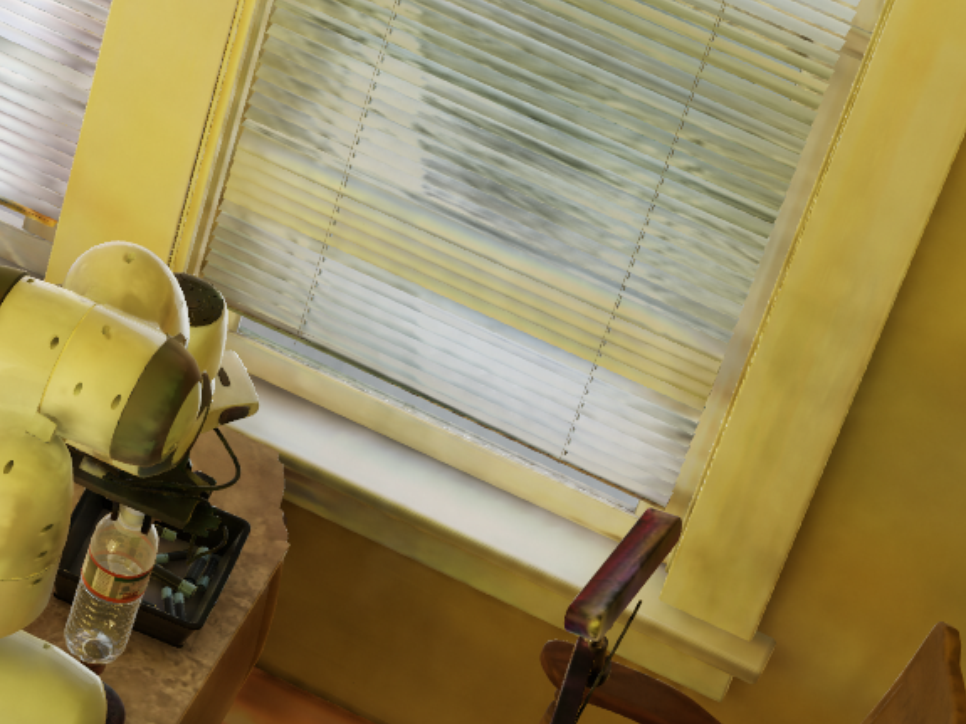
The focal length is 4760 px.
Width of the clear plastic bottle located at (x=110, y=578) please.

About 0.06 m.

